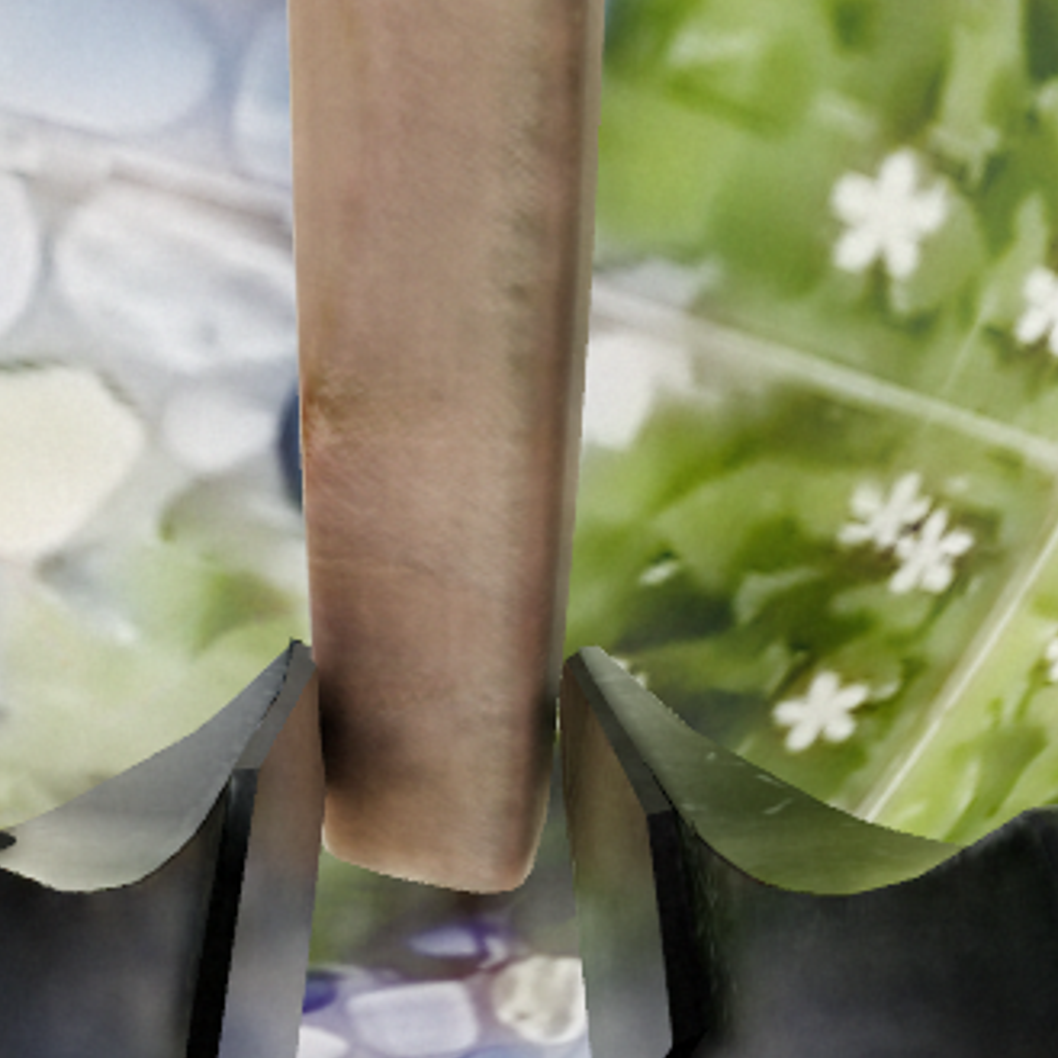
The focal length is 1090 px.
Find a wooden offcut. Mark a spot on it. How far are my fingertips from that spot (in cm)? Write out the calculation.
Where the fingertips would meet: pixel (441, 640), depth ≈ 13.9 cm
Wooden offcut: pixel (413, 56), depth ≈ 9.8 cm
Ahead = object depth − fingertip depth = 9.8 − 13.9 = -4.1 cm
Right of the fingertips ≈ -0.4 cm
Down from the fingertips ≈ -6.3 cm
Distance = √(ahead² + right² + down²) = √((-4.1)² + (-0.4)² + (-6.3)²) = 7.5 cm
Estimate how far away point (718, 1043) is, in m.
0.068
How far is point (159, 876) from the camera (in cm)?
6.7
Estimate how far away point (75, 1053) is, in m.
0.049
